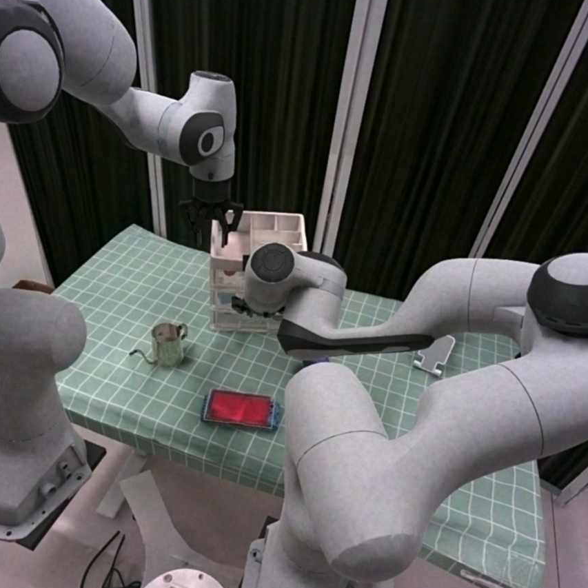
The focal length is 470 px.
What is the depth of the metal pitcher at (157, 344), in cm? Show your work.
Actual size: about 9.3 cm
Edges: (154, 363), (162, 323)
Apparent size = sqrt((162 - 154)^2 + (363 - 323)^2) = 41 px
Distance = focal length * actual size / apparent size = 470 * 9.3 / 41 = 106.6 cm
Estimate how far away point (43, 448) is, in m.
0.762
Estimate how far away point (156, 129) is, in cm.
78.6
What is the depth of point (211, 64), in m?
1.196
